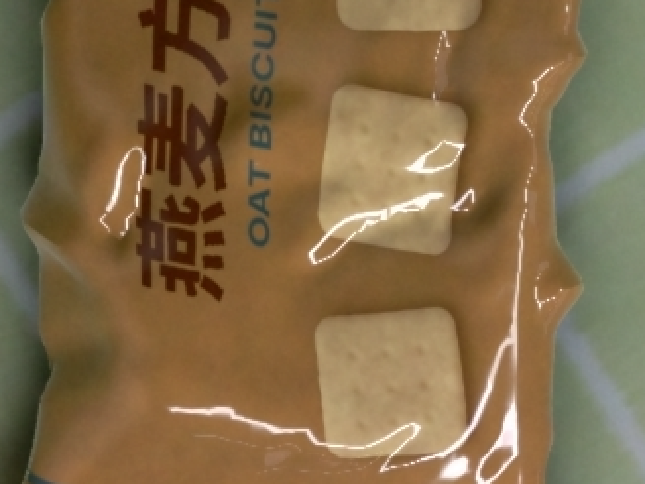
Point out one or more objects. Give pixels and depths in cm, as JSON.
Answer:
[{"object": "brown wrapped biscuit snack", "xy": [368, 38], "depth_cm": 15.8}]

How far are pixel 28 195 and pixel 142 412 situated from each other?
26 mm

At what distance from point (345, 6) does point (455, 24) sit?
0.011m

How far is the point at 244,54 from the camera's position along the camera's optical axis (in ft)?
0.520

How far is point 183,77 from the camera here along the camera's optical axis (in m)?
0.158

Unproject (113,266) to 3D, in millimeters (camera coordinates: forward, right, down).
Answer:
(159, -21, 2)

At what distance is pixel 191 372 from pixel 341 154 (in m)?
0.026

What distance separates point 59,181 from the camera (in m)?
0.161

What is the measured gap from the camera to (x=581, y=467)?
0.185 m

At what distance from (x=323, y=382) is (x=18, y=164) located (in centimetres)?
4.1

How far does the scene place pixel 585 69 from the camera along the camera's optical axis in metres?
0.176

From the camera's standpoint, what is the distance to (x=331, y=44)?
158 millimetres

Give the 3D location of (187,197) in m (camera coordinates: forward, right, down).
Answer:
(0.158, -0.013, -0.004)

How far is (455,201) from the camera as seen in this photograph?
16.4 cm

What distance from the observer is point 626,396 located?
0.183 m
